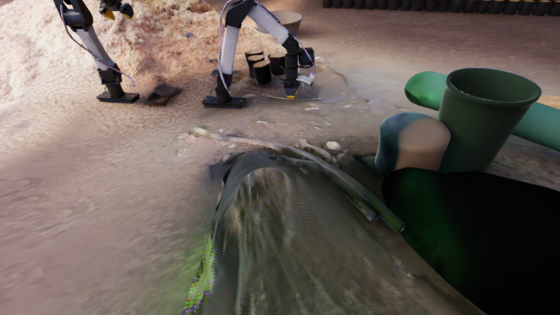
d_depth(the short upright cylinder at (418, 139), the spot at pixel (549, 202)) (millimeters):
169
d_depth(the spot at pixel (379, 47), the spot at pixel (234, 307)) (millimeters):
1298
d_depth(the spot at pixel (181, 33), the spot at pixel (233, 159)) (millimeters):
961
